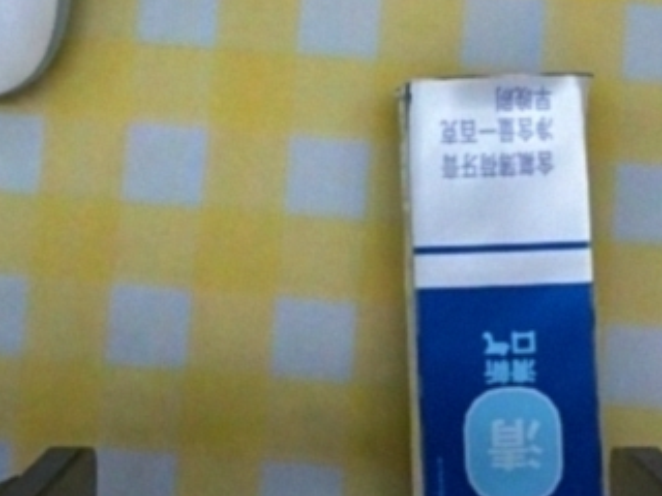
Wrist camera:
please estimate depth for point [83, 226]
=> 32.0 centimeters
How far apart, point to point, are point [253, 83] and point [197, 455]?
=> 12.6 centimeters
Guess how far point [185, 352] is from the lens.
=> 32.3 centimeters
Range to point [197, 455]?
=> 32.5 centimeters
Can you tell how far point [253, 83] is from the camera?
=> 31.6 centimeters
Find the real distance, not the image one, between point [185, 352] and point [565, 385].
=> 12.4 centimeters
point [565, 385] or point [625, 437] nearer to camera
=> point [565, 385]
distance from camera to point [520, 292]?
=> 27.9 centimeters
